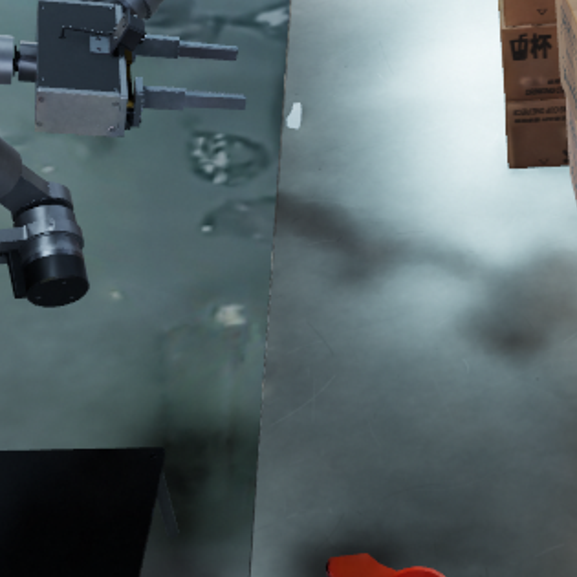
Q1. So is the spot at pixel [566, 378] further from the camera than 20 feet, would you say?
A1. No

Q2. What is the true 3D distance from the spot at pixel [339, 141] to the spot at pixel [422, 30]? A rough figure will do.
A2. 1 foot

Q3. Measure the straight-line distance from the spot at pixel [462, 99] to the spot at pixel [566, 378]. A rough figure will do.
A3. 2 feet

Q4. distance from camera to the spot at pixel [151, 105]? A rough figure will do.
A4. 5 feet

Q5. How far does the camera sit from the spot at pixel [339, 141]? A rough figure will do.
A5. 8 feet

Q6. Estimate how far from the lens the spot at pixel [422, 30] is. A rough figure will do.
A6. 9 feet

